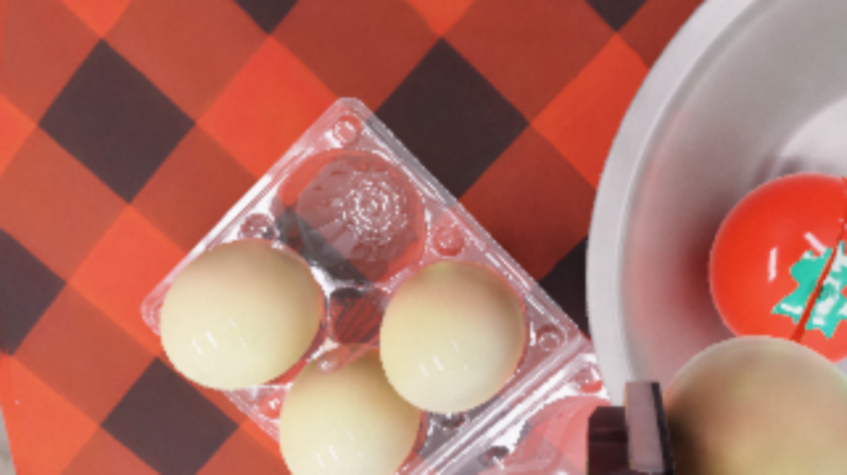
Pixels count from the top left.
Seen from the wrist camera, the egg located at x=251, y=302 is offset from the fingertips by 13.4 centimetres to the left.
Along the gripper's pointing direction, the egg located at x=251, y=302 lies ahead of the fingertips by 8.1 centimetres.
